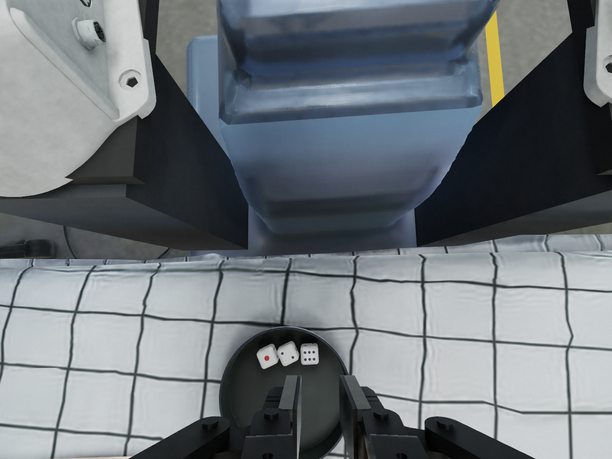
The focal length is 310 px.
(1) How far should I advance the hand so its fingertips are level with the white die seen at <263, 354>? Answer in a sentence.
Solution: I'd say 2.2 inches.
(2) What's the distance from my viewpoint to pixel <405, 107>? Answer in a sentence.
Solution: The depth is 11.4 inches.
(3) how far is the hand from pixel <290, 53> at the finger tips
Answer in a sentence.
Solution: It's 9.8 inches.
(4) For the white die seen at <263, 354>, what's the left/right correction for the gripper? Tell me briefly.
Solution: Estimate: 1.3 inches left.
